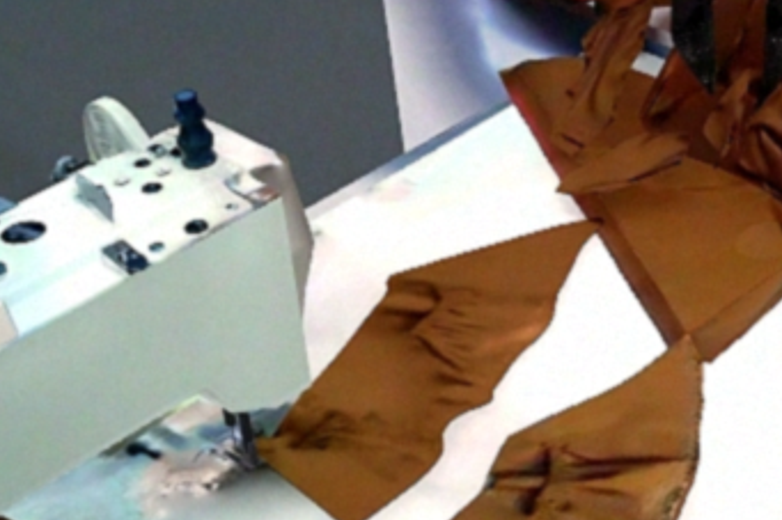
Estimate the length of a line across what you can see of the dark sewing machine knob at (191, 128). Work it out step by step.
Real size ~ 4.4 cm
Edge pixels: (183, 89), (201, 169)
Apparent size = sqrt((201 - 183)**2 + (169 - 89)**2) = 82 px
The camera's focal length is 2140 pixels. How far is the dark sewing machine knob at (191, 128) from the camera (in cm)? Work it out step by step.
Distance = focal length * real size / apparent size = 2140 * 4.4 / 82 = 114.8 cm
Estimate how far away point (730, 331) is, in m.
1.376
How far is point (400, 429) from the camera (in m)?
1.309
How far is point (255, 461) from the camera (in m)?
1.279
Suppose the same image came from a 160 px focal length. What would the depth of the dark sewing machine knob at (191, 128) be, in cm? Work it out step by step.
Distance = focal length * real size / apparent size = 160 * 4.4 / 82 = 8.6 cm
